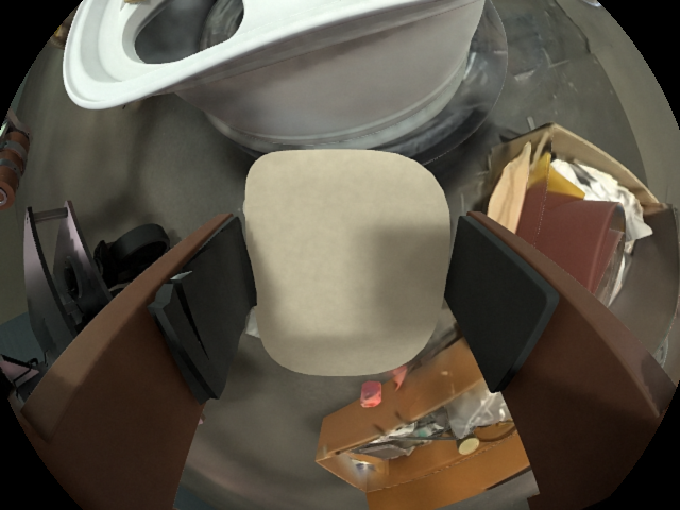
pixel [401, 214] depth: 2.5 inches
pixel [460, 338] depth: 18.4 inches
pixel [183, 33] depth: 9.2 inches
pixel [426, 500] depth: 15.2 inches
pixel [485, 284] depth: 1.8 inches
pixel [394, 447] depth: 18.6 inches
